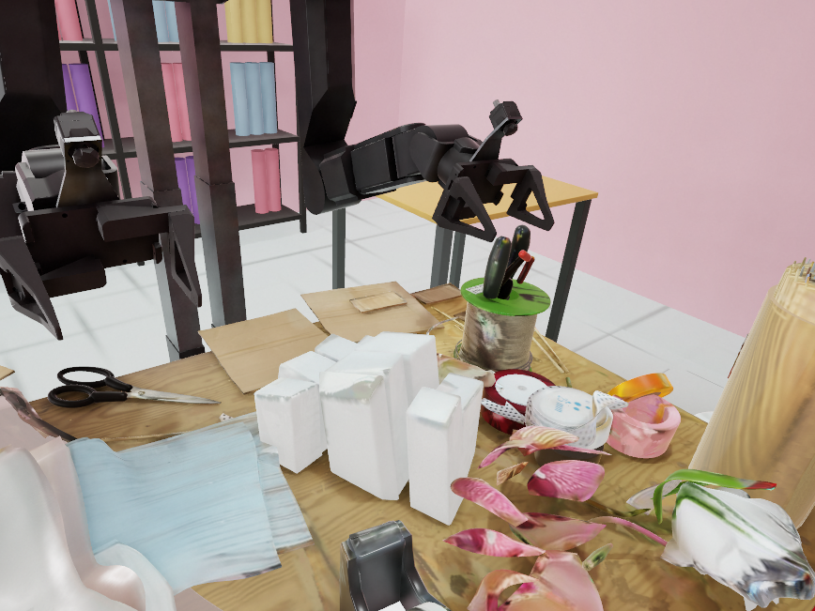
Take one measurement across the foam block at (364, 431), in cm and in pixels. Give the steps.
Actual size ≈ 12.7 cm
Edge pixels: (363, 351), (365, 489)
Size in the image = √((365 − 363)² + (489 − 351)²) = 138 px
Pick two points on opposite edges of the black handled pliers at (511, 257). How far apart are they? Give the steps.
Actual size ≈ 8.4 cm
Edge pixels: (496, 297), (525, 225)
Size in the image = √((525 − 496)² + (297 − 225)²) = 78 px
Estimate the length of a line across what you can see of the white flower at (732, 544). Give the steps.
Actual size ≈ 9.8 cm
Edge pixels: (719, 474), (746, 610)
Size in the image = √((746 − 719)² + (610 − 474)²) = 139 px
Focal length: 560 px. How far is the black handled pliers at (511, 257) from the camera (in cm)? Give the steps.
Depth = focal length × actual size ÷ size in the image = 560 × 8.4 ÷ 78 = 60.3 cm
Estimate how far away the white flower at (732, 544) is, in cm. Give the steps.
Depth = focal length × actual size ÷ size in the image = 560 × 9.8 ÷ 139 = 39.5 cm
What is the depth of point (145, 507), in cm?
44.5
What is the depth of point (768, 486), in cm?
35.4
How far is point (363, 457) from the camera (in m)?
0.490
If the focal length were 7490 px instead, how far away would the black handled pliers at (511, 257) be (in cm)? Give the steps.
Depth = focal length × actual size ÷ size in the image = 7490 × 8.4 ÷ 78 = 806.6 cm
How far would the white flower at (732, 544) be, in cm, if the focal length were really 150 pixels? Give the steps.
Depth = focal length × actual size ÷ size in the image = 150 × 9.8 ÷ 139 = 10.6 cm
